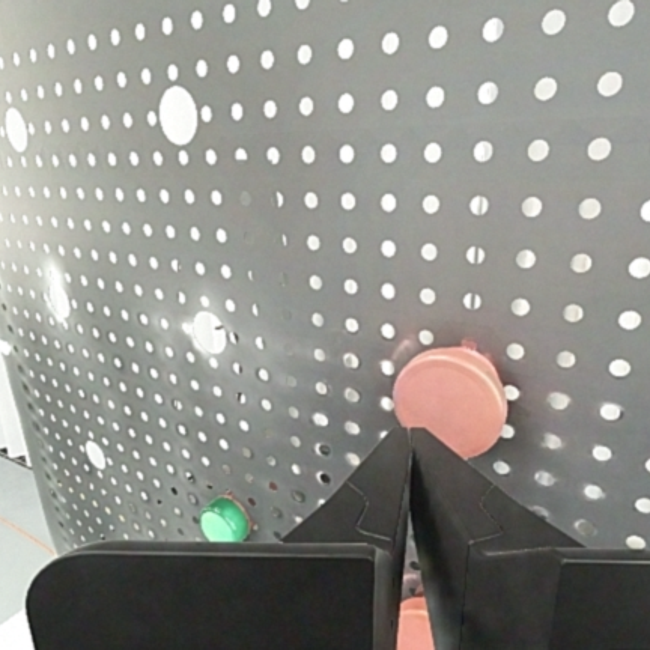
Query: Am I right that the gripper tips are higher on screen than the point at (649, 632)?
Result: Yes.
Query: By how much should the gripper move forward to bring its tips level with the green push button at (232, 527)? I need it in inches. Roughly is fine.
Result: Looks like 4 in.
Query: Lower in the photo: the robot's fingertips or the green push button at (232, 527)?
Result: The green push button at (232, 527) is lower in the photo.
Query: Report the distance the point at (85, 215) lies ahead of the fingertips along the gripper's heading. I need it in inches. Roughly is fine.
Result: 5 in in the pointing direction.
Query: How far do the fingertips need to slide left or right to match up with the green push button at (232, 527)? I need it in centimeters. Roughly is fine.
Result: Probably 9 cm to the left.
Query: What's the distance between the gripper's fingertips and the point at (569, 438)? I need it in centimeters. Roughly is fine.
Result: Roughly 7 cm.
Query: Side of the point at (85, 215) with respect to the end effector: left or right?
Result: The answer is left.
